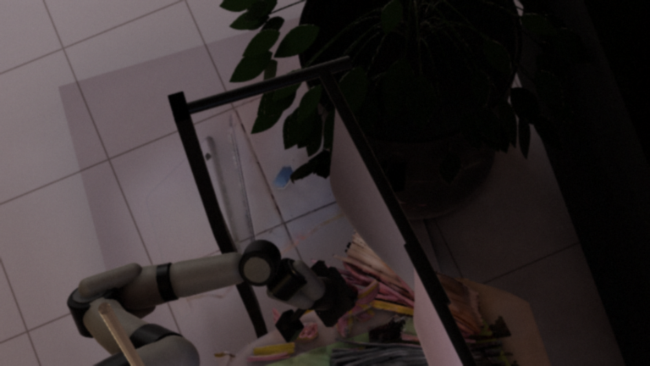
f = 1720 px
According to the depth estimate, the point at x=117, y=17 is 3.9 m from the camera.
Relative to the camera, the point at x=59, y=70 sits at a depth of 3.8 m.
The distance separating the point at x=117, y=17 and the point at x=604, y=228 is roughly 1.2 m.
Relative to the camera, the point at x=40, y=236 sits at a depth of 3.7 m.
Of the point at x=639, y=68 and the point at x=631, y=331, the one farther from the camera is the point at x=631, y=331.
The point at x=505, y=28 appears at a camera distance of 3.3 m.
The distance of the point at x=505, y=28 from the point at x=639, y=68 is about 0.4 m.
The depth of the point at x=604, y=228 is 3.3 m.
